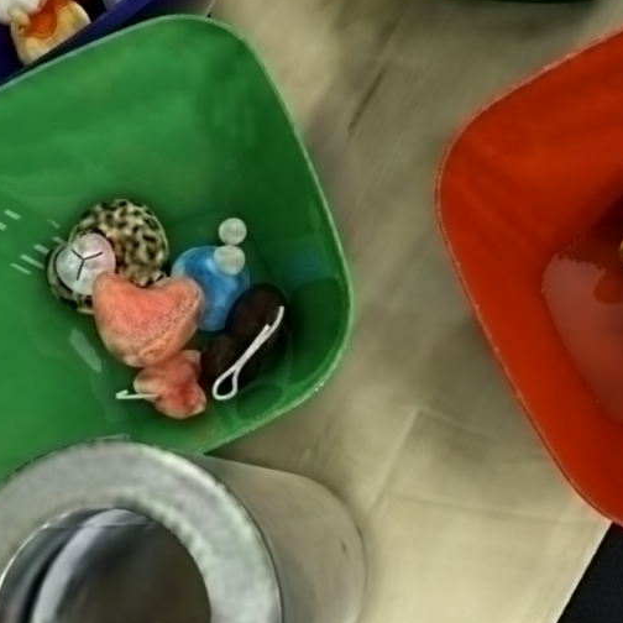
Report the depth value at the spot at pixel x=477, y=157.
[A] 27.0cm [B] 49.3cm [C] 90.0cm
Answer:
A
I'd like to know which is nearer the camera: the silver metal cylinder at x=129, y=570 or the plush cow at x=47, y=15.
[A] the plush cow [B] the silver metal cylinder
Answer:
B
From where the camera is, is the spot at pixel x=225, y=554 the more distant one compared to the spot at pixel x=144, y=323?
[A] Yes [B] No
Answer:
B
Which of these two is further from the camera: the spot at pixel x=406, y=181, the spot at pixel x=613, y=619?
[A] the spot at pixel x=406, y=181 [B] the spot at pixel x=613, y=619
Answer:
B
